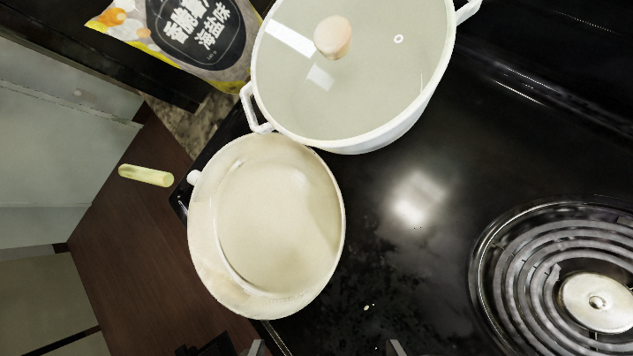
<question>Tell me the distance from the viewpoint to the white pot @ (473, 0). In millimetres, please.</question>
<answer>About 238 millimeters from the camera.</answer>
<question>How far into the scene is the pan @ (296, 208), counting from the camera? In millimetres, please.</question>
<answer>381 millimeters or so.</answer>
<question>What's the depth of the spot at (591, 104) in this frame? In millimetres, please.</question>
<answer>274 millimeters from the camera.</answer>
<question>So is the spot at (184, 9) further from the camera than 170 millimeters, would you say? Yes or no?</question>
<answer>Yes</answer>
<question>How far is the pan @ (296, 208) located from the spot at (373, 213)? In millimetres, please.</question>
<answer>About 126 millimeters apart.</answer>
